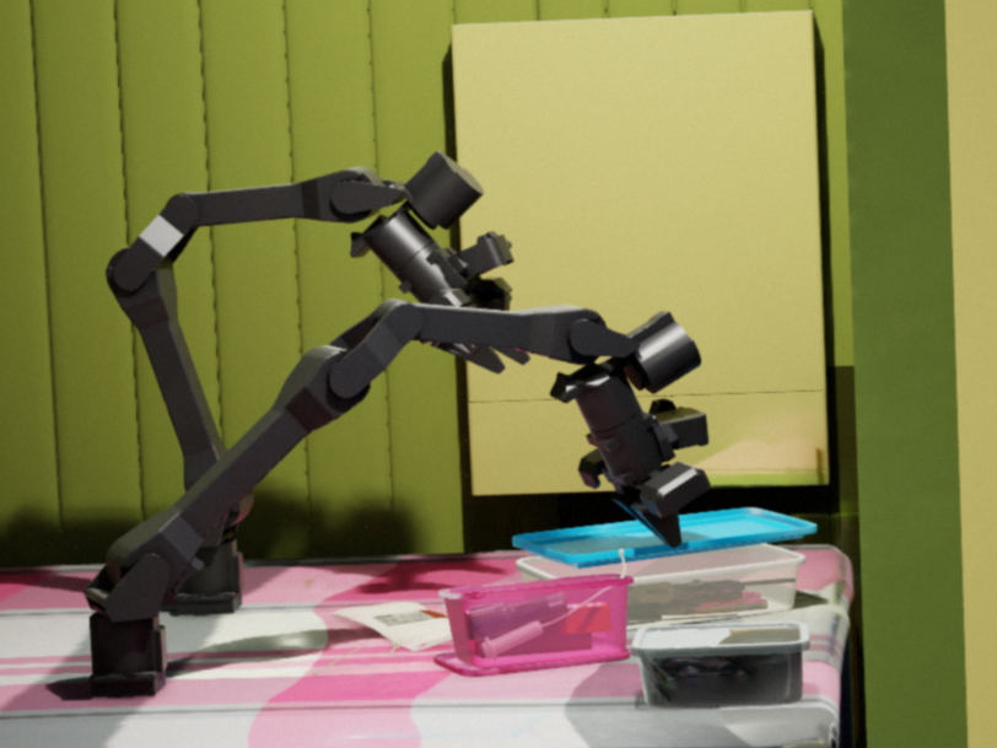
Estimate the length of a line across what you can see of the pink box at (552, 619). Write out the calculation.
Actual span ≈ 17.4 cm
Edge pixels: (450, 629), (627, 613)
Apparent span = √((627 - 450)² + (629 - 613)²) = 178 px
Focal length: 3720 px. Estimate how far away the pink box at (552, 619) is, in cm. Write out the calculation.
Depth = focal length × actual span / apparent span = 3720 × 17.4 / 178 = 363.6 cm
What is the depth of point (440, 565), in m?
4.312
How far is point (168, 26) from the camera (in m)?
4.416
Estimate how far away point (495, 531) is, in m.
4.460
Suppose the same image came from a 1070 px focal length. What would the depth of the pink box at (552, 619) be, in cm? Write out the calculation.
Depth = focal length × actual span / apparent span = 1070 × 17.4 / 178 = 104.6 cm
